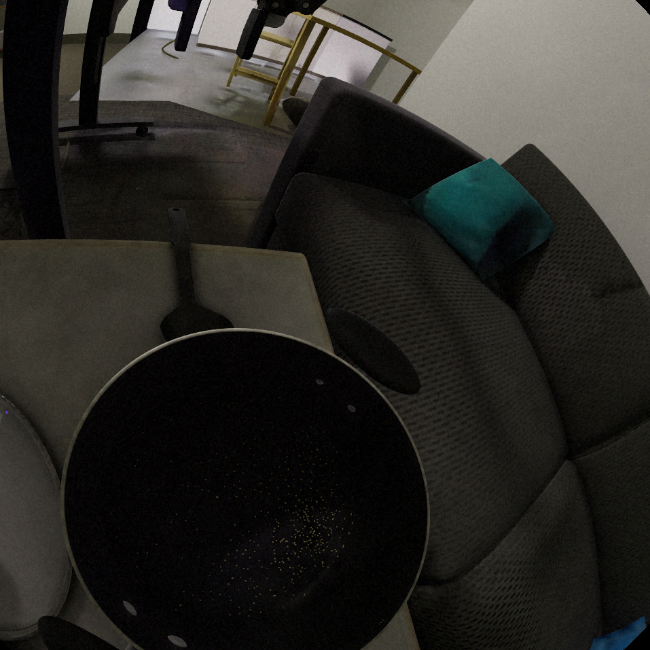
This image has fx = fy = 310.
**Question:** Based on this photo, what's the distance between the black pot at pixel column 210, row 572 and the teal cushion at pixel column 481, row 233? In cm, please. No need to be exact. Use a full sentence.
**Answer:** Going straight from the black pot at pixel column 210, row 572 to the teal cushion at pixel column 481, row 233 covers 72 centimetres.

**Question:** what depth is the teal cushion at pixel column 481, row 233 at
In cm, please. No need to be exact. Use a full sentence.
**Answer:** The camera is separated from the teal cushion at pixel column 481, row 233 by 60 centimetres.

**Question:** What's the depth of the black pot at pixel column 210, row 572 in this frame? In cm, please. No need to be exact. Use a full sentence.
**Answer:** From the lens, the black pot at pixel column 210, row 572 is about 18 centimetres away.

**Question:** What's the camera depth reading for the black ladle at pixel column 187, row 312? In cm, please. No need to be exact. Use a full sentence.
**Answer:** From where the picture was taken, the black ladle at pixel column 187, row 312 is about 29 centimetres away.

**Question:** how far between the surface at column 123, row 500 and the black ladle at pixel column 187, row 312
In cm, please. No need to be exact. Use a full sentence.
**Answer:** The vector from the surface at column 123, row 500 to the black ladle at pixel column 187, row 312 has a length of 19 centimetres.

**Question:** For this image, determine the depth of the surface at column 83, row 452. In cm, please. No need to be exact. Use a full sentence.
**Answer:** By my estimate, the surface at column 83, row 452 is 12 centimetres from the camera.

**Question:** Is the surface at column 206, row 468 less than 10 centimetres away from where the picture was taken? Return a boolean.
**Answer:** false

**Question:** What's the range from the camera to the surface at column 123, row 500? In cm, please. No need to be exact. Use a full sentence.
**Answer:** The depth of the surface at column 123, row 500 is 18 centimetres.

